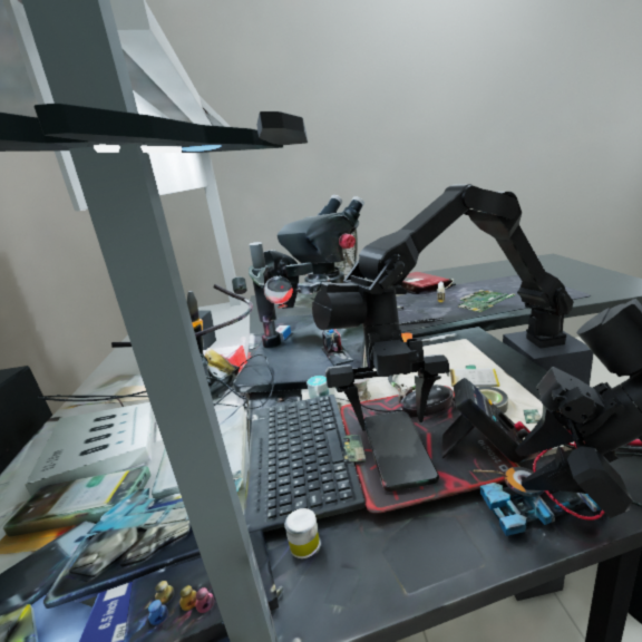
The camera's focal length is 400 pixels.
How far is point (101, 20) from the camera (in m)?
0.187
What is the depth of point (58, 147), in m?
0.192
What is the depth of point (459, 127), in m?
2.049
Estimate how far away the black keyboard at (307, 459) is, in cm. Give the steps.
True size ≈ 14.3 cm
Endpoints: (247, 473), (344, 451)
Size in the image = √((344 - 247)² + (473 - 451)²) = 99 px
Depth = focal length · true size / size in the image = 400 · 14.3 / 99 = 57.8 cm
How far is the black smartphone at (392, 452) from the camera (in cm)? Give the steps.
True size ≈ 7.8 cm
Endpoints: (374, 458), (423, 443)
Size in the image = √((423 - 374)² + (458 - 443)²) = 51 px
Depth = focal length · true size / size in the image = 400 · 7.8 / 51 = 61.2 cm
